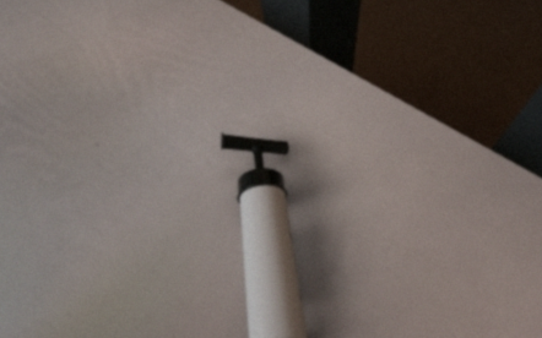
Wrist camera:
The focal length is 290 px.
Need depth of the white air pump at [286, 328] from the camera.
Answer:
about 15.5 centimeters
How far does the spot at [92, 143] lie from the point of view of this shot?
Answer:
about 31.8 centimeters
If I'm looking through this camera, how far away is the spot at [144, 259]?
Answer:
about 23.2 centimeters
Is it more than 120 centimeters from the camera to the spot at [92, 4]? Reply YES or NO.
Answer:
NO
